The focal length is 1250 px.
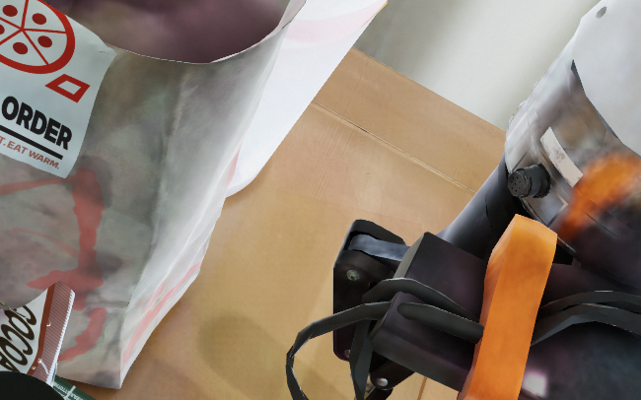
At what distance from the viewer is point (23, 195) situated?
21.56 inches

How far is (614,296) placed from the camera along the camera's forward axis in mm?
389

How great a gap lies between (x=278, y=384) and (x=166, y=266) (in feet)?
0.452

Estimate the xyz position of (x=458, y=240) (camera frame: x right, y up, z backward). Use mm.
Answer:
(50, -15, -467)

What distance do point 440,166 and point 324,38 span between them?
0.254 meters

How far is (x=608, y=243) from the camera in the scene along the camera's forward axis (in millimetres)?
405

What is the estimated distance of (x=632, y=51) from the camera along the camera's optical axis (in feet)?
1.248

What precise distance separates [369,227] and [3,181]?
0.539ft

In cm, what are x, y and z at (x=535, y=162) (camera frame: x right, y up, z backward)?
(6.9, 1.2, -41.4)

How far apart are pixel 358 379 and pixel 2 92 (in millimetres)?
204

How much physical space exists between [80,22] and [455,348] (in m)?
0.311

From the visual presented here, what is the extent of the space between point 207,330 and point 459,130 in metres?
0.296

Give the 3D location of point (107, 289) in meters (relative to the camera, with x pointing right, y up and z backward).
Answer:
(-0.103, -0.043, -0.599)

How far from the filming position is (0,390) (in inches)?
15.46

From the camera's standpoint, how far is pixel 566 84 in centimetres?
40.4

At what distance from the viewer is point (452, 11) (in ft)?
4.503

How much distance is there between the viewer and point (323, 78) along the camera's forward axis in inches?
28.90

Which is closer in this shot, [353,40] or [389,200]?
[353,40]

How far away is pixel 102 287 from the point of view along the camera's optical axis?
0.596 meters
